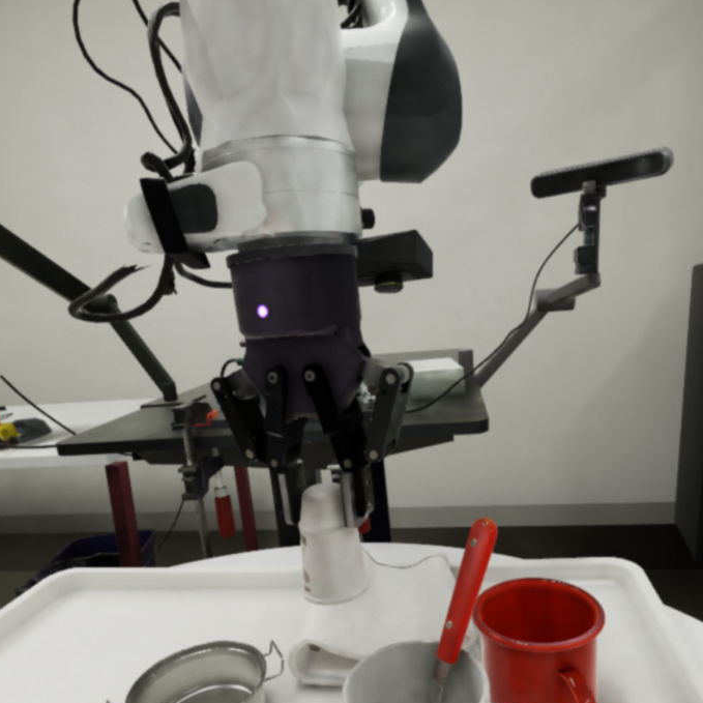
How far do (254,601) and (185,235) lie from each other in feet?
1.423

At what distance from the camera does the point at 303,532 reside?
1.164ft

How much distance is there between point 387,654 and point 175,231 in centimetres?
26.8

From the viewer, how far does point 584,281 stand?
2.650ft

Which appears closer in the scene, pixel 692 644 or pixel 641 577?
pixel 692 644

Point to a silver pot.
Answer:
[170, 694]

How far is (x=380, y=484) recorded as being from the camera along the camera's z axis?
1.537 metres

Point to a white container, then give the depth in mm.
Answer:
(334,545), 349 mm

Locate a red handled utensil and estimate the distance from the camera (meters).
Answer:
[484,526], 0.321 meters

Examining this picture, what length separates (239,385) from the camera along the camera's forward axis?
0.375 meters

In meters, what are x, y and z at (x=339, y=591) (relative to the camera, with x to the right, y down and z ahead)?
(-0.008, 0.155, 0.349)

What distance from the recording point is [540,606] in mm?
409

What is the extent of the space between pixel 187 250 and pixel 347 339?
0.314ft

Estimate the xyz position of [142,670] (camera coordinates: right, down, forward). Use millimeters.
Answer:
(-185, 285, 491)

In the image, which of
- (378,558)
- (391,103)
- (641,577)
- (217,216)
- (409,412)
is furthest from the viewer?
(409,412)

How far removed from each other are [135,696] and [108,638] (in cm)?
16.9

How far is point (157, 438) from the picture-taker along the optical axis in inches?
30.84

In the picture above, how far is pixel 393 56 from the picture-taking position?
39.1 centimetres

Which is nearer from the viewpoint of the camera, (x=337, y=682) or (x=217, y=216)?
(x=217, y=216)

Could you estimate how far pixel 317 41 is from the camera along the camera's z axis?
317mm
